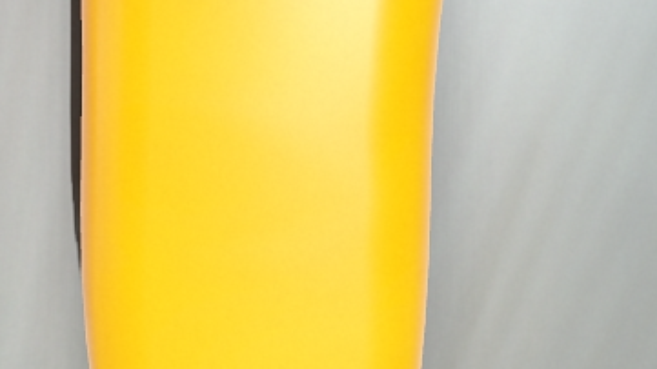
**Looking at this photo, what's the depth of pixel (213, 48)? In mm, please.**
93

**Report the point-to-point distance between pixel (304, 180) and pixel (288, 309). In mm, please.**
11

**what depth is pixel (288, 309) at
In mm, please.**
104

